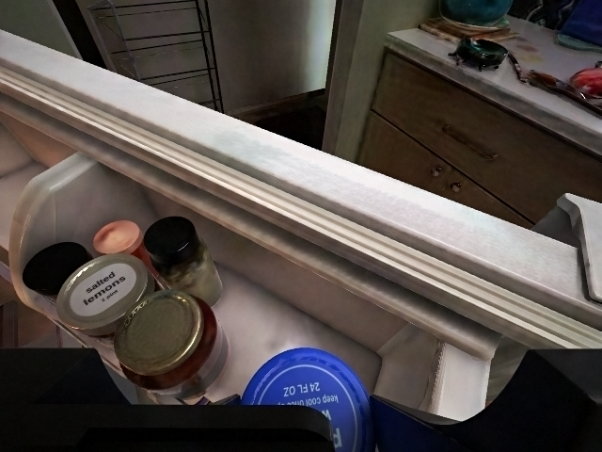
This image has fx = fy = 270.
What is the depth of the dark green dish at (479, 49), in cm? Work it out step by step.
Actual span ≈ 12.2 cm
Opposite edges: (456, 48), (503, 60)
Apparent span = √((503 − 456)² + (60 − 48)²) = 49 px
Depth = focal length × actual span ÷ apparent span = 270 × 12.2 ÷ 49 = 67.2 cm
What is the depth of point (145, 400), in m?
0.870
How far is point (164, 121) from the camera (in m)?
0.199
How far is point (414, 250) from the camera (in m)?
0.153
